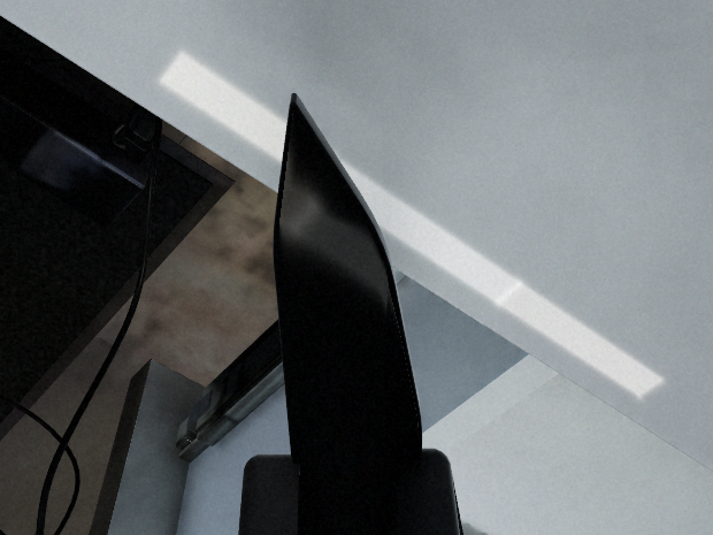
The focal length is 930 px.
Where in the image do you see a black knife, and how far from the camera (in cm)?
(322, 257), 8.6 cm

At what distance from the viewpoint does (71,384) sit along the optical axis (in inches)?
56.65

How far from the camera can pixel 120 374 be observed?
4.672ft

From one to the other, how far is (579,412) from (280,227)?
35.2 centimetres

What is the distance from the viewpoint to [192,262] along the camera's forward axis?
128.2 centimetres

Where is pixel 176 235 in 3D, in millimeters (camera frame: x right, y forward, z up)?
(-241, 1248, 43)

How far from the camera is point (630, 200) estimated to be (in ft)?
0.501

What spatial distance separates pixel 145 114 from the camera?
1.065 meters

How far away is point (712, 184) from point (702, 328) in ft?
0.106

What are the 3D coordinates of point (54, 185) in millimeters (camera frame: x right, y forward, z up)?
(-337, 1038, 91)

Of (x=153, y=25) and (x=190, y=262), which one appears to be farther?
(x=190, y=262)

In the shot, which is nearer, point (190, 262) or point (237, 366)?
point (237, 366)

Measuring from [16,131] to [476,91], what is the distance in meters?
0.942

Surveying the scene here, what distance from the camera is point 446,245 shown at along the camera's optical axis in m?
0.159

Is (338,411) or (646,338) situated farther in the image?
(646,338)

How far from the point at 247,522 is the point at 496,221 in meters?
0.075

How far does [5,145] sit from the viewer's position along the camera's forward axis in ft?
3.293

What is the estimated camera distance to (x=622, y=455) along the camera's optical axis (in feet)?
1.412
